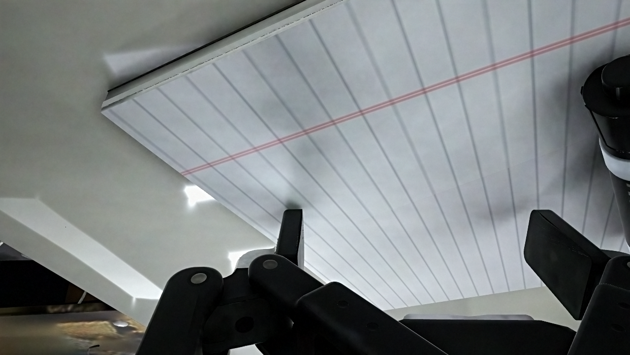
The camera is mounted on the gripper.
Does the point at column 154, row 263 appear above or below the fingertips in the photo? In the photo, the point at column 154, row 263 is below the fingertips.
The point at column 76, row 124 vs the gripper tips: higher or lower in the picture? The point at column 76, row 124 is higher in the picture.
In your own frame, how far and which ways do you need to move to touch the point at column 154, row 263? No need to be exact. The point at column 154, row 263 is 12 centimeters to the left, 4 centimeters down and 3 centimeters forward.
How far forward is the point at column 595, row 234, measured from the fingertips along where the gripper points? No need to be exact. 1 centimeter from the fingertips.
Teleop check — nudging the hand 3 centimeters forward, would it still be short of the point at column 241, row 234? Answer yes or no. no
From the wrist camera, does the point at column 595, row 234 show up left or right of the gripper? I'd say right.
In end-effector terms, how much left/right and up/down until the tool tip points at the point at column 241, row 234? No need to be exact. Needs 7 centimeters to the left and 2 centimeters down to point at the point at column 241, row 234.
